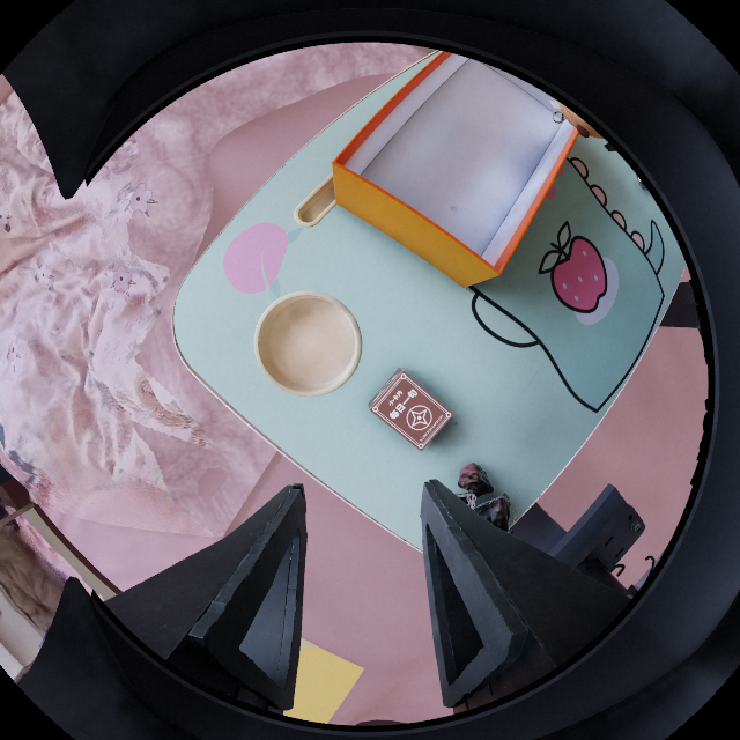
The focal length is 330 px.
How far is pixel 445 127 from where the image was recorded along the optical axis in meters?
0.235

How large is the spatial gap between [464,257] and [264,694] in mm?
226

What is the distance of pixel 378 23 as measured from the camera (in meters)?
0.009

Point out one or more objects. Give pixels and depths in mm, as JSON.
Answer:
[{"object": "brown card pack", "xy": [401, 408], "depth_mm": 245}]

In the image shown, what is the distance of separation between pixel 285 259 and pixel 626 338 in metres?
0.346

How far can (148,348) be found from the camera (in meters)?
0.405

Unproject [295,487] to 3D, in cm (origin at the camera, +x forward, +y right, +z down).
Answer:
(9.3, -2.3, 3.6)

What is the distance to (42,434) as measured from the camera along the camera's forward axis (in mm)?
315

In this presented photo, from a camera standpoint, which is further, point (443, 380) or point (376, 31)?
point (443, 380)

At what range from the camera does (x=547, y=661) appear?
0.024 metres

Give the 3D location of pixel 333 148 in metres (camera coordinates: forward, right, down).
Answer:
(0.236, -0.032, -0.192)

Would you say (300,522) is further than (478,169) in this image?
No

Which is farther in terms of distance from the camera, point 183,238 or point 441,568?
point 183,238

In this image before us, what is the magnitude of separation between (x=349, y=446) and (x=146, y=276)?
1.314 ft

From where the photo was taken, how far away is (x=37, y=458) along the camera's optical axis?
1.023 feet

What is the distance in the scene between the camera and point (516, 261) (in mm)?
256

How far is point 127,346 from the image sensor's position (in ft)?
1.290

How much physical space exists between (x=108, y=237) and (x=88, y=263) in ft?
0.295
